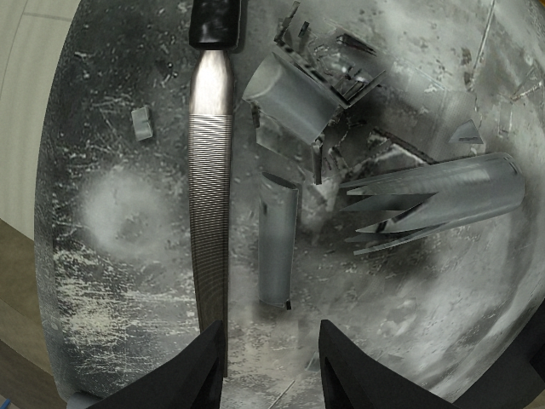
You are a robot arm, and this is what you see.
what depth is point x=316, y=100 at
106 mm
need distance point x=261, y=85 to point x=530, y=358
662 mm
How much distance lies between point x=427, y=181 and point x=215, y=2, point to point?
135 mm
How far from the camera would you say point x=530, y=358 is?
333 mm
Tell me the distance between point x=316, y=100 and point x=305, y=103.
5 mm
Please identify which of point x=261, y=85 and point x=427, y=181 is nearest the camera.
point x=261, y=85
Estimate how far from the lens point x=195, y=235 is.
162 mm
